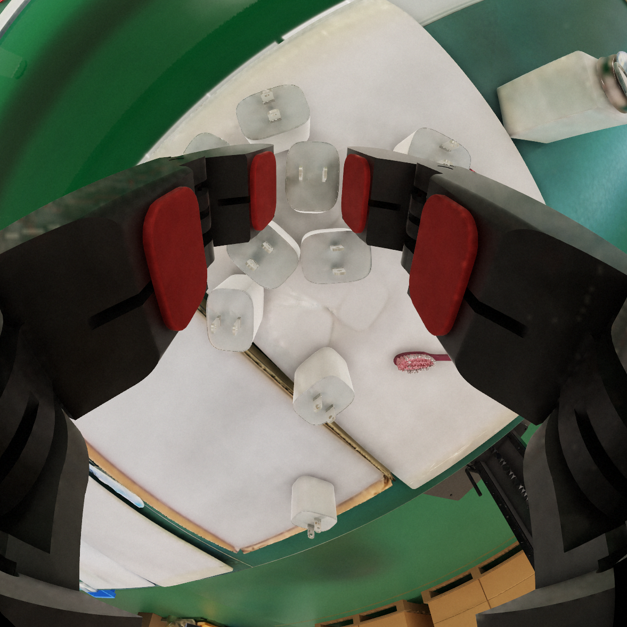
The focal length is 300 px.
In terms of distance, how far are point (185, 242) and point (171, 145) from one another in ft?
0.601

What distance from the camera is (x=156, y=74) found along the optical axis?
184 millimetres

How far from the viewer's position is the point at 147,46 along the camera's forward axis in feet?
0.567

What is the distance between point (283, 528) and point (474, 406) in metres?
0.266

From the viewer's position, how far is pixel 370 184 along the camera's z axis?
113mm

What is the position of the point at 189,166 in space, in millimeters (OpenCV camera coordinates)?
(-39, -46, 83)

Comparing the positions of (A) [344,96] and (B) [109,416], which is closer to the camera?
(A) [344,96]

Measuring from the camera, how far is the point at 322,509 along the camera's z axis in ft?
0.791

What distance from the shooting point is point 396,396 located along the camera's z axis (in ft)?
0.837

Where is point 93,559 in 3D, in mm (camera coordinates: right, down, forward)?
(-506, 572, 407)

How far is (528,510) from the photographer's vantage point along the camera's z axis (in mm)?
469

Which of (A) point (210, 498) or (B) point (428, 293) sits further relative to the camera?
(A) point (210, 498)

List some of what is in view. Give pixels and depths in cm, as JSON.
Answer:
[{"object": "white power adapter", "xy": [311, 163], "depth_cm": 15.4}]

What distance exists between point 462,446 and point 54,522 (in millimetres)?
340

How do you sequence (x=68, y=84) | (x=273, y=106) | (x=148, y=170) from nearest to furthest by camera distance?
(x=148, y=170) → (x=273, y=106) → (x=68, y=84)

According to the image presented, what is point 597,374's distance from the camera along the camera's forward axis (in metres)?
0.034

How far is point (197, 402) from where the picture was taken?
249 mm

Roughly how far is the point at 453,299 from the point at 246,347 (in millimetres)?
144
